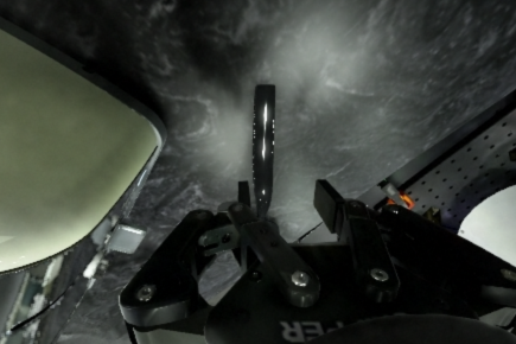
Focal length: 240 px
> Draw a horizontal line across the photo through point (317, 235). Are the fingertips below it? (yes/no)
No
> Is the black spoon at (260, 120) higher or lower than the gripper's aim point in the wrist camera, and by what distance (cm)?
up 4.0
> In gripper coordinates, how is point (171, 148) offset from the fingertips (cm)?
left 9.7, up 1.1, forward 8.3
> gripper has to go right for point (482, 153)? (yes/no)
Yes
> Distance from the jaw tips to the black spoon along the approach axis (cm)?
7.2
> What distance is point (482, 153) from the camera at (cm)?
36.6
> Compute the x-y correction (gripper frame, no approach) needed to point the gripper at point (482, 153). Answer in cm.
right 34.9, down 3.0
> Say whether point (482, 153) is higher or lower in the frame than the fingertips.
Higher
